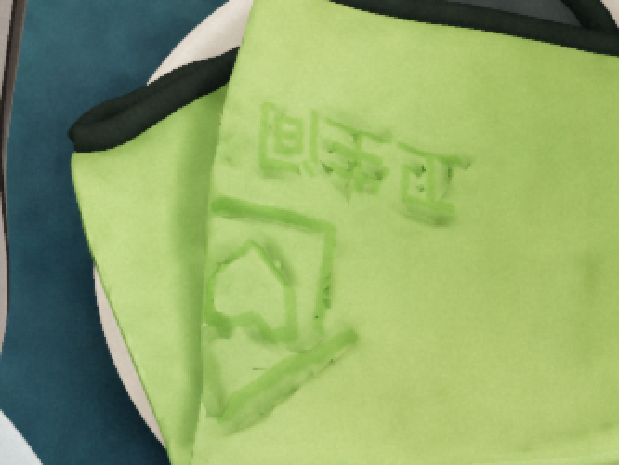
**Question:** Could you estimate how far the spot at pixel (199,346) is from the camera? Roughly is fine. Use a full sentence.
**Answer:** The spot at pixel (199,346) sits 1.6m from the camera.

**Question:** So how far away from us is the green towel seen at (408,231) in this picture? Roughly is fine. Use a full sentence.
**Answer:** The green towel seen at (408,231) sits 1.6m from the camera.

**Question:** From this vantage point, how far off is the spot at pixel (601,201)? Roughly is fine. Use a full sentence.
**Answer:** Looking through the camera, the spot at pixel (601,201) is about 1.6m away.

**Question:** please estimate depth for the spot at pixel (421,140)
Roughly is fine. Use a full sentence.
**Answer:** The camera is separated from the spot at pixel (421,140) by 1.6m.

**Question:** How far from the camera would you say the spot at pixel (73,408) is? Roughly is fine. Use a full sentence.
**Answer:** In this image, the depth of the spot at pixel (73,408) is roughly 1.6m.

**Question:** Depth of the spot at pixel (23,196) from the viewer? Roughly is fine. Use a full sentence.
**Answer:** Looking through the camera, the spot at pixel (23,196) is about 1.6m away.

